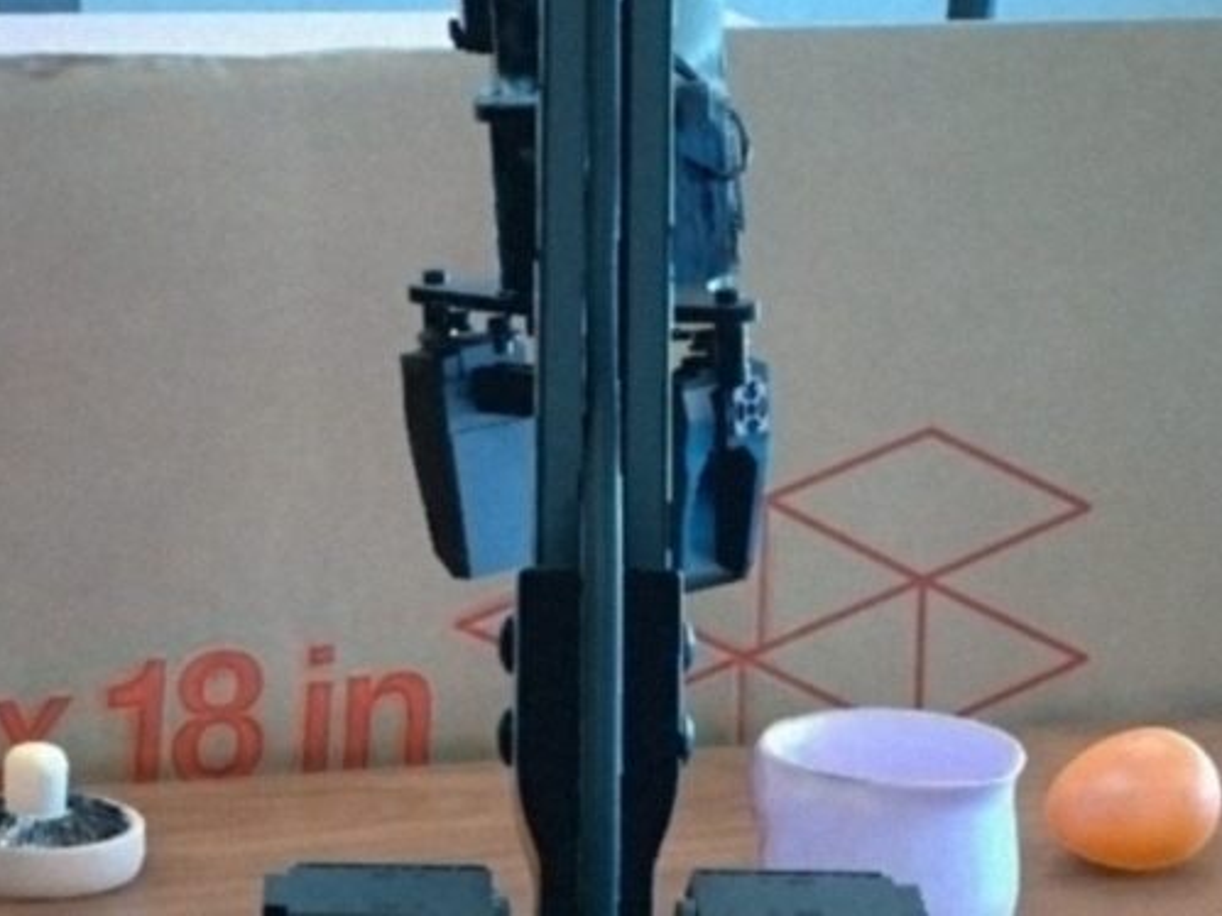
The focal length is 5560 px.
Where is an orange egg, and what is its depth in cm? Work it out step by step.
Location: (1098, 802)
Endpoints: (1133, 729), (1133, 869)
Span in the image = 869 - 729 = 140 px
Real span ≈ 3.1 cm
Depth = focal length * real span / span in the image = 5560 * 3.1 / 140 = 123.1 cm
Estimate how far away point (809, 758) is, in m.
1.205
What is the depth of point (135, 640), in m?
1.292
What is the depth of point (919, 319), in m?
1.337
